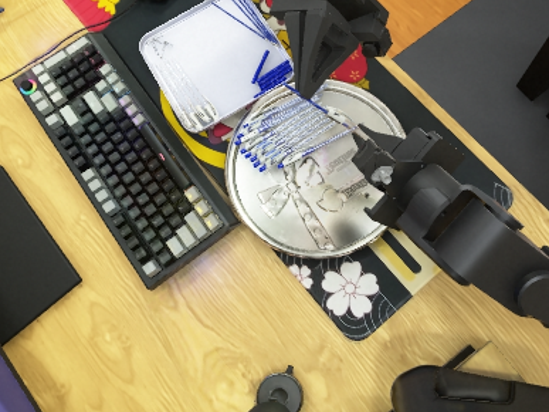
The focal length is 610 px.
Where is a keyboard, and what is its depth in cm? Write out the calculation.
Location: (82, 94)
Opposite edges: (80, 186), (167, 123)
Span in pixels = √((167 - 80)² + (186 - 123)²) = 107 px
Actual span ≈ 14.9 cm
Depth = focal length · actual span / span in pixels = 610 · 14.9 / 107 = 84.9 cm
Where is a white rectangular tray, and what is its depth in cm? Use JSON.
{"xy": [206, 43], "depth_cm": 91.8}
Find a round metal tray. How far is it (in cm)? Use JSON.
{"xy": [321, 193], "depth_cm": 83.2}
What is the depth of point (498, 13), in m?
1.443
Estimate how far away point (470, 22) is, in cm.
144.3
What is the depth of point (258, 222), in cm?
82.7
